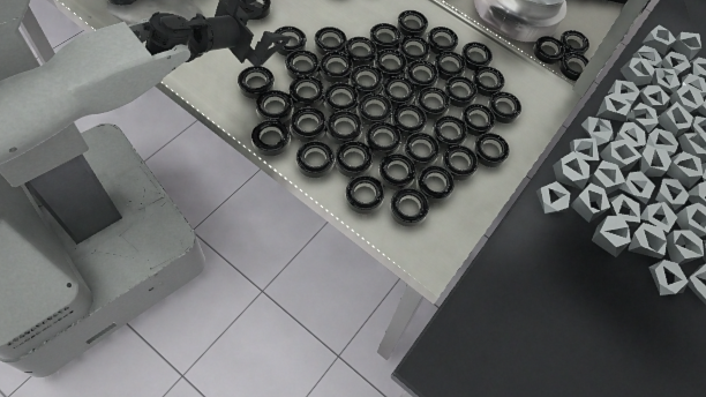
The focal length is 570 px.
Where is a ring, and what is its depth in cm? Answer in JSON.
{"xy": [313, 111], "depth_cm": 116.1}
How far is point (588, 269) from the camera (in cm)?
111.0
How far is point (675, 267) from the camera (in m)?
1.124
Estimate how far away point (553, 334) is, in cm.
102.8
